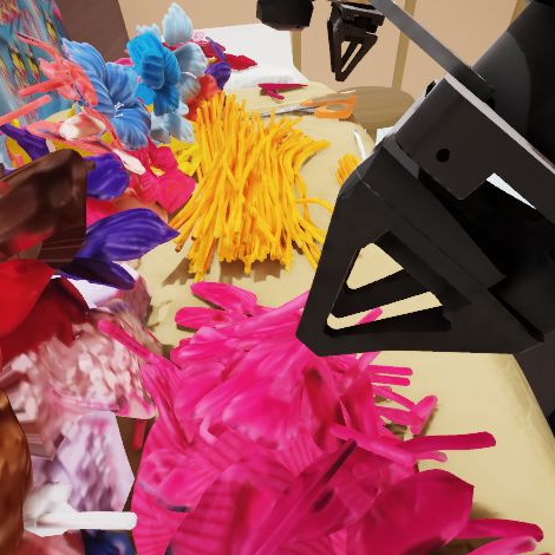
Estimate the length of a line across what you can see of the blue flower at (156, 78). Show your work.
Physical span ≈ 10.7 cm
Opposite edges: (148, 30), (162, 115)
Apparent span = sqrt((162 - 148)^2 + (115 - 30)^2) = 86 px
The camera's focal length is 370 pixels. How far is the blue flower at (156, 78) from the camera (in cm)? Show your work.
Depth = focal length * physical span / apparent span = 370 * 10.7 / 86 = 46.0 cm
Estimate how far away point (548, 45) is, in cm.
8.0
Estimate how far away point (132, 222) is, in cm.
26.0
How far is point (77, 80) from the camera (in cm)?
31.1
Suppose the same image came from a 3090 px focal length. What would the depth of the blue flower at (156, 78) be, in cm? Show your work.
Depth = focal length * physical span / apparent span = 3090 * 10.7 / 86 = 384.5 cm
